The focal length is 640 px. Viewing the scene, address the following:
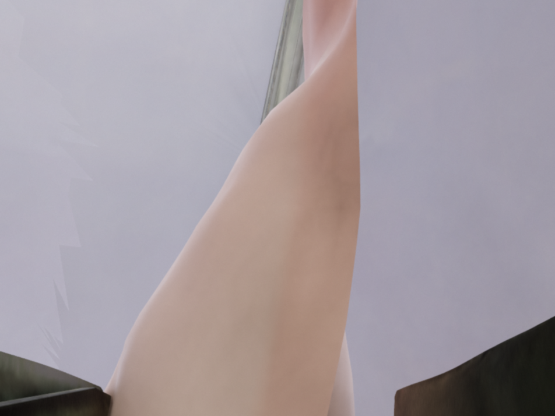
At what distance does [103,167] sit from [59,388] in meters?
0.509

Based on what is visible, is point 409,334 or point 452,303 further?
point 409,334

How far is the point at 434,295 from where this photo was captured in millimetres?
452

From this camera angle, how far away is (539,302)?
37.5 centimetres

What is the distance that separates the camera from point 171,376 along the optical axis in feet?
0.250

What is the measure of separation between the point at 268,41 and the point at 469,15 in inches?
8.70

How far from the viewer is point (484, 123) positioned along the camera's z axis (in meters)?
0.434

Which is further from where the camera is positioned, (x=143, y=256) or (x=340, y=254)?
(x=143, y=256)

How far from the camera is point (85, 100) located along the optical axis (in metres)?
0.558

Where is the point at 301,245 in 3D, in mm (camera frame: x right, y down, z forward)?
(3, 4, 74)

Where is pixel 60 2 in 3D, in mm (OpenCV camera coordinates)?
(-182, -172, 535)

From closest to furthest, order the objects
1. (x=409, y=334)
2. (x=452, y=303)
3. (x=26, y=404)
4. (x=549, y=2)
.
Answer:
(x=26, y=404) → (x=549, y=2) → (x=452, y=303) → (x=409, y=334)

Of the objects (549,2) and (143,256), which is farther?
(143,256)

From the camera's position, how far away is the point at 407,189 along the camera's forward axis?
19.44 inches

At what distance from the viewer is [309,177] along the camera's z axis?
0.076 metres

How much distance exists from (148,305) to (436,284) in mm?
386

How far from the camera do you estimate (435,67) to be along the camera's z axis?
48.6 cm

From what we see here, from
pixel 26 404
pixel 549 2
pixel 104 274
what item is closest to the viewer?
pixel 26 404

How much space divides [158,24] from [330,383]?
1.807 feet

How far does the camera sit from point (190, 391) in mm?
74

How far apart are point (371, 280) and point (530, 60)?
0.206m

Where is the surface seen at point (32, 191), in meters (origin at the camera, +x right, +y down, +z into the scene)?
(-0.213, -0.014, 0.552)

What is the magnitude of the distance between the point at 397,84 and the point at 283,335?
477 mm
